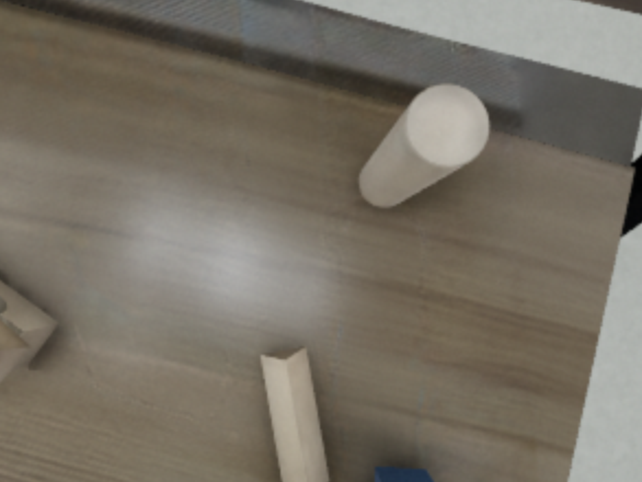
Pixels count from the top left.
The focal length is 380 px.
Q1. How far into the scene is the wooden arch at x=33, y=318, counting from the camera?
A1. 0.191 metres.

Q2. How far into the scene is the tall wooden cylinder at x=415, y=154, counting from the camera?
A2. 0.134 metres.

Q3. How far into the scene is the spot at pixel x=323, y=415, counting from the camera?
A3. 0.213 metres.

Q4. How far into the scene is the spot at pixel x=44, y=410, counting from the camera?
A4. 0.201 metres.

